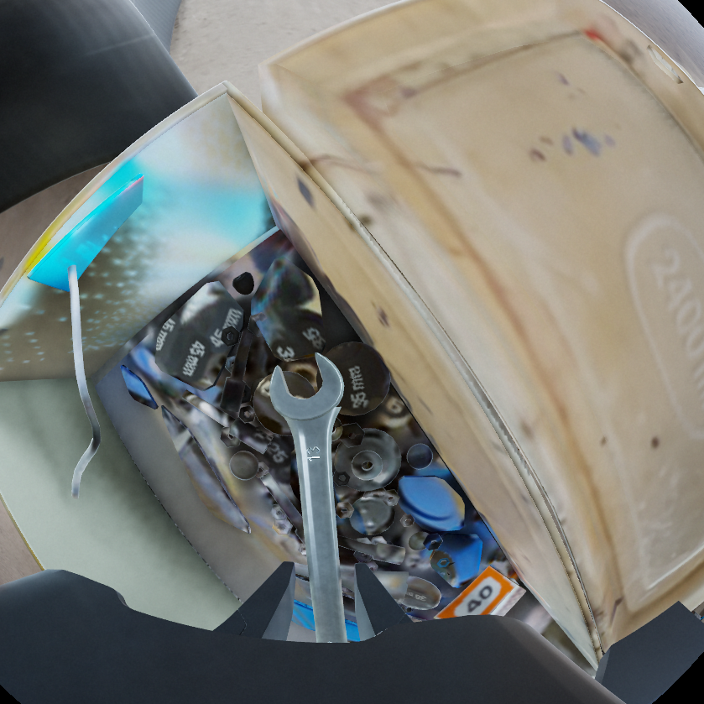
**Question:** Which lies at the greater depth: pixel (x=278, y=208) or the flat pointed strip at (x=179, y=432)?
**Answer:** flat pointed strip at (x=179, y=432)

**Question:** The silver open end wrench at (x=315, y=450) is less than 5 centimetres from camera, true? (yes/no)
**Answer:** No.

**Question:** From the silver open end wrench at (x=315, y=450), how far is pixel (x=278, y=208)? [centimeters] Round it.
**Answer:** 11

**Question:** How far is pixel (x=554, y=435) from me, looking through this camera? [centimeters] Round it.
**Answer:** 9

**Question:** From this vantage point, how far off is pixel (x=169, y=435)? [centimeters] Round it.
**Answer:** 17

